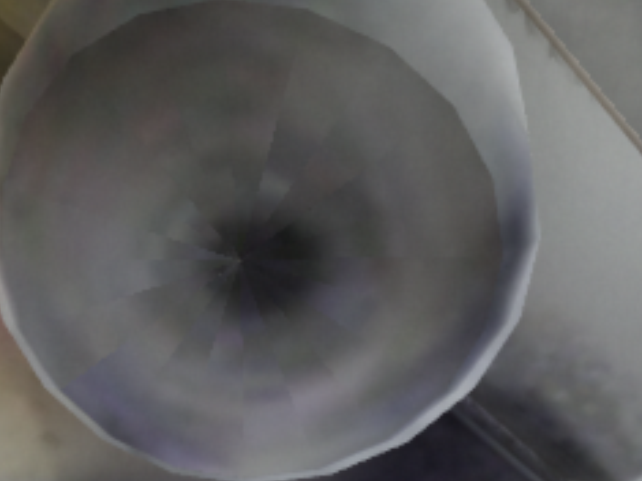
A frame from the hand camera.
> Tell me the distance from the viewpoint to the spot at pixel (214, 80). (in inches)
3.6 inches
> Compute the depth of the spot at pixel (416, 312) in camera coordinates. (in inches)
3.9 inches
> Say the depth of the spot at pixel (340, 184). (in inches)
3.7 inches
